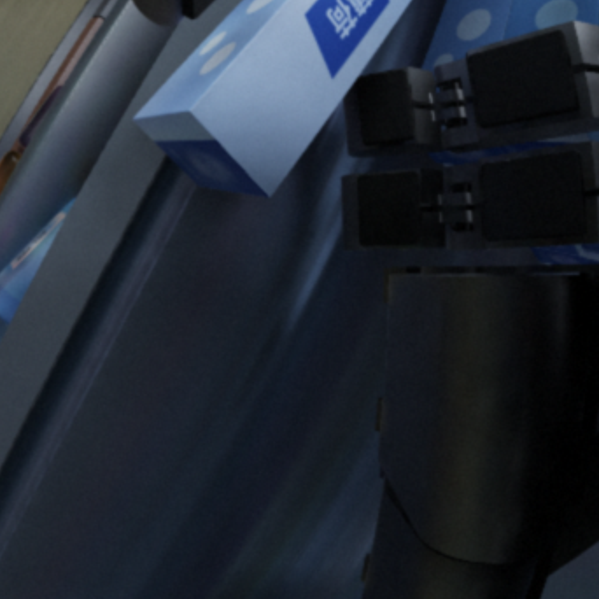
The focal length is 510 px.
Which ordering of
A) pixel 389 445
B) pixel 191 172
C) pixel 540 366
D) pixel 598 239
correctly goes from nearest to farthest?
1. pixel 540 366
2. pixel 389 445
3. pixel 598 239
4. pixel 191 172

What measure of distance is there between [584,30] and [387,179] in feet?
0.228

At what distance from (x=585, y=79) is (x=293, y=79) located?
74 millimetres

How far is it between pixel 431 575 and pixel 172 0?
4.49 inches

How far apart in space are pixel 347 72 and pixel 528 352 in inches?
4.37

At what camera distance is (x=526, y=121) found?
0.389 ft

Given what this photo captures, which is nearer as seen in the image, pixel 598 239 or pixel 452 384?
pixel 452 384

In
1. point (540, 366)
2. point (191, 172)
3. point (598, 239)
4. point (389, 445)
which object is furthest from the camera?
point (191, 172)

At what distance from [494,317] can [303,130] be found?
96 mm

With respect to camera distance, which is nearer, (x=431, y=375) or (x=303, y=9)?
(x=431, y=375)

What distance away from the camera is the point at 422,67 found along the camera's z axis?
194 mm

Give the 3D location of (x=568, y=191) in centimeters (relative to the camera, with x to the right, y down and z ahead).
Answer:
(6.8, -2.3, 11.4)

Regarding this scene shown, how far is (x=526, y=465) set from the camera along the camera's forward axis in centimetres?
3.6

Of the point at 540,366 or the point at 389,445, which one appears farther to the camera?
the point at 389,445

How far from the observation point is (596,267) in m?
0.075

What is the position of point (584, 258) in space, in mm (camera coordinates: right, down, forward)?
(156, -15, 252)

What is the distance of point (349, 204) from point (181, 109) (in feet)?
0.205

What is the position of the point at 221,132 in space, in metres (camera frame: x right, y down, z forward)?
(-0.017, -0.037, 0.108)

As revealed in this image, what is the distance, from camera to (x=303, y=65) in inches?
4.63

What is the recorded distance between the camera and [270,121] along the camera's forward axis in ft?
0.379

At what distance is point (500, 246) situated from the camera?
13.1cm

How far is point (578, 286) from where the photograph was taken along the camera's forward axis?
0.117 feet

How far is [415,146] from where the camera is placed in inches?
5.63
